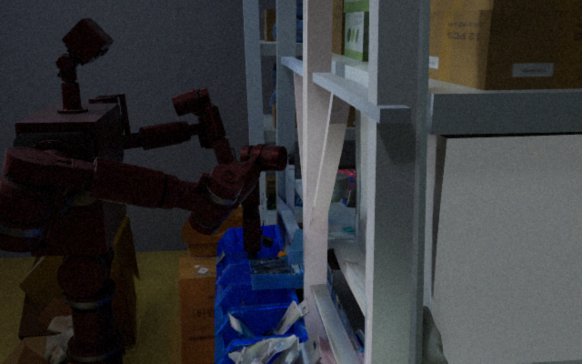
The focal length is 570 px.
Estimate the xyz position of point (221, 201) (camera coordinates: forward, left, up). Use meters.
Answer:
(1.063, 0.130, -0.037)

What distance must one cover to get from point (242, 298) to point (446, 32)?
763 mm

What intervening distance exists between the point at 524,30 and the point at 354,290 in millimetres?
536

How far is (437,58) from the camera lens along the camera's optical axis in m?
0.762

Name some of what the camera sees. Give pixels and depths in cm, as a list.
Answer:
- blue bin (235, 234): 161.6 cm

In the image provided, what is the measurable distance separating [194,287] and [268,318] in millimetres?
1062

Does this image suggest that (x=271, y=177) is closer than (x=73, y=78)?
No

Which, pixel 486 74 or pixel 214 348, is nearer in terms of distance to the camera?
pixel 486 74

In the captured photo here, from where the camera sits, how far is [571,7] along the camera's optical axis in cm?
65.6

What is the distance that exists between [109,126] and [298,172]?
4.100 feet

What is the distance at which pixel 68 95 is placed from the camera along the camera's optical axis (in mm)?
1294

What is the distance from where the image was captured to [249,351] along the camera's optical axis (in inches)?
38.67

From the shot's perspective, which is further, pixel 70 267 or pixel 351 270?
pixel 70 267

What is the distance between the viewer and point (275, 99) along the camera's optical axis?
2426 millimetres

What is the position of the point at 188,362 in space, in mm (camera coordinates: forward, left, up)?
(2249, 404, -713)

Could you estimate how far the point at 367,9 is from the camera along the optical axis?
44.09 inches

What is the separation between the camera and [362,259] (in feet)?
3.548

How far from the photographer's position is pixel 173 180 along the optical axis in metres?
1.050
